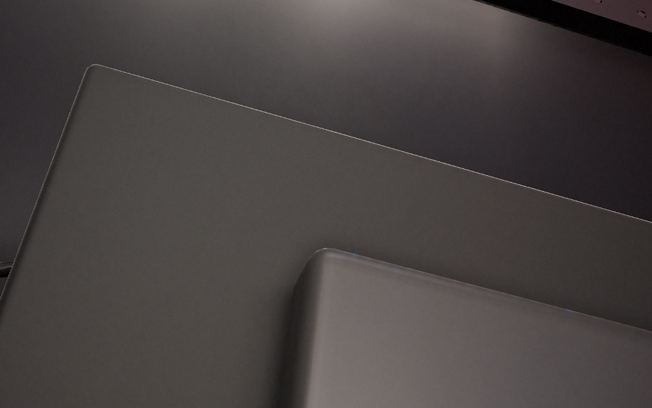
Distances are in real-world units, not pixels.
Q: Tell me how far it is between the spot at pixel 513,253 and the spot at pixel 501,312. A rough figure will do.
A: about 4cm
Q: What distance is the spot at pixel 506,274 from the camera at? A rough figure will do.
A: about 22cm
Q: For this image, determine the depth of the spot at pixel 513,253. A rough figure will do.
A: about 23cm
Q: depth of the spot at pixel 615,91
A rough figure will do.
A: about 43cm
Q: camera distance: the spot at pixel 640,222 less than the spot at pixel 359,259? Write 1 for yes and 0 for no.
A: 0
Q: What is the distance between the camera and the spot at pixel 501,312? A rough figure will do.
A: about 19cm
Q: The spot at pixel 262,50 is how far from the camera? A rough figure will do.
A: about 37cm
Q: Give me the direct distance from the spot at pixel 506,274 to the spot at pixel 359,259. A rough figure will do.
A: about 5cm
